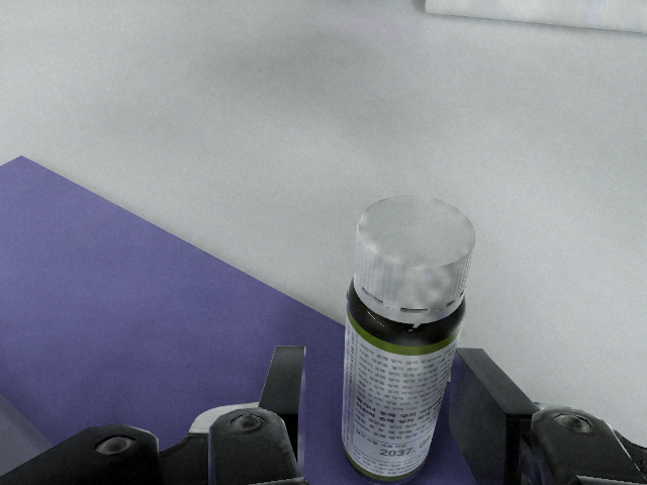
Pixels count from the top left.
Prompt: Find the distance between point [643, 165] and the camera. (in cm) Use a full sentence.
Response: From the viewpoint of this photo, point [643, 165] is 25.6 cm away.

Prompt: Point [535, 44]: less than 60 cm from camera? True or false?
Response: True.

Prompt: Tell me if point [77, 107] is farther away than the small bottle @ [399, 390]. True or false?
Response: True.

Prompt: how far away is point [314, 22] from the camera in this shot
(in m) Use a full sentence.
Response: The distance between the lens and point [314, 22] is 0.437 m.

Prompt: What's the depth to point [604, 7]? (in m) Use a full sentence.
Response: Seen from the camera, point [604, 7] lies at a depth of 0.406 m.

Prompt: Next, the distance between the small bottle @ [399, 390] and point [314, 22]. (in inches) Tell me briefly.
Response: Straight-line distance, the small bottle @ [399, 390] to point [314, 22]: 15.9 in.

